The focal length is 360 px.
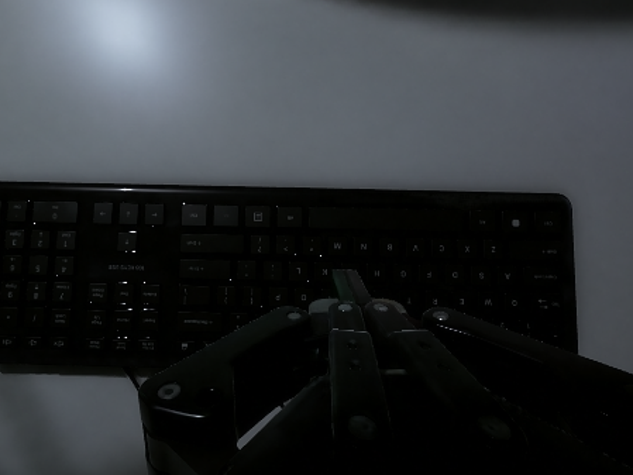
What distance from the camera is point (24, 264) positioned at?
246 millimetres

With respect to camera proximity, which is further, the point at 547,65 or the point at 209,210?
the point at 547,65

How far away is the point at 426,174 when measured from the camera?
292 millimetres

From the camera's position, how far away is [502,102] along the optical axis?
29.6cm

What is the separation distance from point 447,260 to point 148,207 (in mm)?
227

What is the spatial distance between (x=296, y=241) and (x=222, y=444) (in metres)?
0.19

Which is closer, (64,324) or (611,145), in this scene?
(64,324)

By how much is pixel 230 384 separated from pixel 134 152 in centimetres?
24.6

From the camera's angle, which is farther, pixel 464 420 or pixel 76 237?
pixel 76 237

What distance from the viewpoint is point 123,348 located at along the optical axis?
0.811 feet

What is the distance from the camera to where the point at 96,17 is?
0.869 feet

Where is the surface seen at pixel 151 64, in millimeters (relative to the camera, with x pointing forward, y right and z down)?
(270, -133, -139)

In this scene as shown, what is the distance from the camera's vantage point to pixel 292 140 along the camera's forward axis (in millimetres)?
281

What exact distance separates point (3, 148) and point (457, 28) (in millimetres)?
374

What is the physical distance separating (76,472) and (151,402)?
292 millimetres

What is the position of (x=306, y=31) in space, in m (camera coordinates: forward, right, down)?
(0.281, -0.010, -0.164)

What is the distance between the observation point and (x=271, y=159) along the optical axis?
0.28 meters

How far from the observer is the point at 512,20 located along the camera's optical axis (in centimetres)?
29.5

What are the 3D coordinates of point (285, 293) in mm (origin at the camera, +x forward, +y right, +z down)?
(262, -25, 41)

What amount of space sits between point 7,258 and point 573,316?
42.0 cm

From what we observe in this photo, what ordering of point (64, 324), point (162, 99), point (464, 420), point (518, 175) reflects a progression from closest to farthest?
point (464, 420)
point (64, 324)
point (162, 99)
point (518, 175)

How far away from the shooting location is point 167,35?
27.0 centimetres

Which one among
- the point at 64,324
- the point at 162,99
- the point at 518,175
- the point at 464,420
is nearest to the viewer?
the point at 464,420
